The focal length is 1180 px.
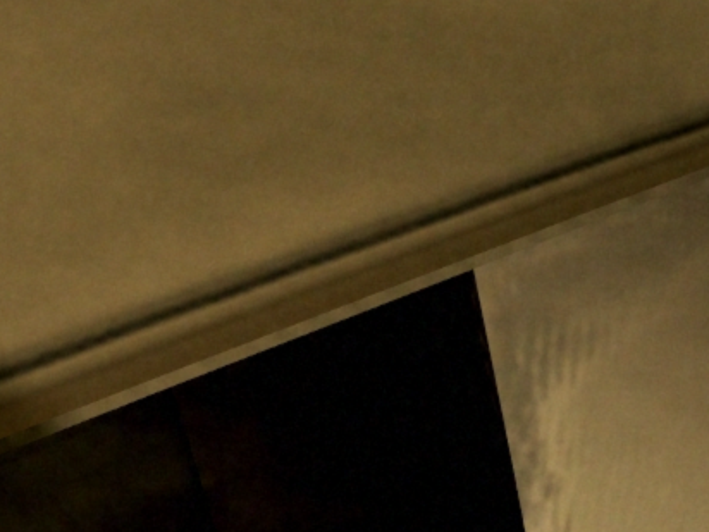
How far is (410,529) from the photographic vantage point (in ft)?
1.75

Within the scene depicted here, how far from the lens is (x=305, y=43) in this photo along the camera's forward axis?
14.1 cm

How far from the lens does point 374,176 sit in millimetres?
162

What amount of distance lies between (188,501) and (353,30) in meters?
0.36

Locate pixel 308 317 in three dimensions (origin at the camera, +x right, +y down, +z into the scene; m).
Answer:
(-0.006, 0.007, 0.162)

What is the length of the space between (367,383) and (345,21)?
14.46 inches

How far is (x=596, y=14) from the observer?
0.541 feet

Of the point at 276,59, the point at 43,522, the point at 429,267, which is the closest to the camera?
the point at 276,59

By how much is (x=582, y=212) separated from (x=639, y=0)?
32 mm

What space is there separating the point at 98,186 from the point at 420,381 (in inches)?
15.14

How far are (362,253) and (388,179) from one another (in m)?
0.01

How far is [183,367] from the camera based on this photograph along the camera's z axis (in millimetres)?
154

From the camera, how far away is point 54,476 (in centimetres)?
44.8

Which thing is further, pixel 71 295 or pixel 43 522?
pixel 43 522

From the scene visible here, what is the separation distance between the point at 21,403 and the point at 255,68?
0.05m

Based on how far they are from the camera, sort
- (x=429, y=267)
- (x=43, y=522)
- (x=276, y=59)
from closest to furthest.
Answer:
1. (x=276, y=59)
2. (x=429, y=267)
3. (x=43, y=522)

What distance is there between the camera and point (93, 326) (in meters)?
0.15

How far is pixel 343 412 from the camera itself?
499 millimetres

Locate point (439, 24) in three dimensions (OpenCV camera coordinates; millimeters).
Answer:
(11, -31, 151)

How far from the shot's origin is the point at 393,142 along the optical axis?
160 mm

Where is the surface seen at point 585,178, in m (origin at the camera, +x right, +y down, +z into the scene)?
(0.036, -0.014, 0.185)

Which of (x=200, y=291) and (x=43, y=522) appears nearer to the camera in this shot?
(x=200, y=291)
